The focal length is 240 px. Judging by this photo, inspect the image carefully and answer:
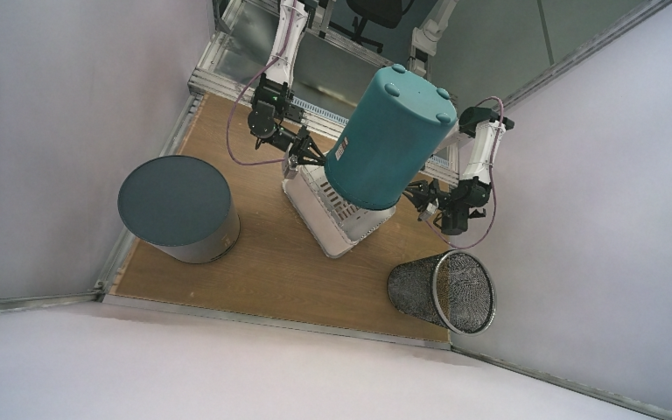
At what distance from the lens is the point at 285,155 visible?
592 mm

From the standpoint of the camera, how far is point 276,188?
33.28 inches

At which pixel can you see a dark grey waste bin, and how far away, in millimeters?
(155, 212), 452 millimeters

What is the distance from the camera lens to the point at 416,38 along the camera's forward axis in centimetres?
130.2

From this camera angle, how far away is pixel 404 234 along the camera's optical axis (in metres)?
0.99

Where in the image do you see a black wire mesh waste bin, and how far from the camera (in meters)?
[435, 309], 0.637 meters

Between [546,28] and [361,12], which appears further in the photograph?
[361,12]

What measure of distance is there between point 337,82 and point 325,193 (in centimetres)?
64.2

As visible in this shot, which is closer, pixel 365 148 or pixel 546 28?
pixel 365 148

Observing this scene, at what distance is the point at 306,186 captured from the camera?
2.418 ft

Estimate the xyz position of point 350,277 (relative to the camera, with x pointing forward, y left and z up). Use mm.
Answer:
(852, -52, -246)

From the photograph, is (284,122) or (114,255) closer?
(114,255)

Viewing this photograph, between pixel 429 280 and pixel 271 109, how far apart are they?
59.5 cm

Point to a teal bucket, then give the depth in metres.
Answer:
(395, 124), 0.448 metres

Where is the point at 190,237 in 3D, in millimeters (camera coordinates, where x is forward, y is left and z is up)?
(461, 286, -54)

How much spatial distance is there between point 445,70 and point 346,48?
1091 mm

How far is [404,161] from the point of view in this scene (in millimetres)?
501

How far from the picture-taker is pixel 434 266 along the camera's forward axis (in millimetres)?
672

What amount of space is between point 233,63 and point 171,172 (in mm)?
673

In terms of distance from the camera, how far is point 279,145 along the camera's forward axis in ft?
1.97
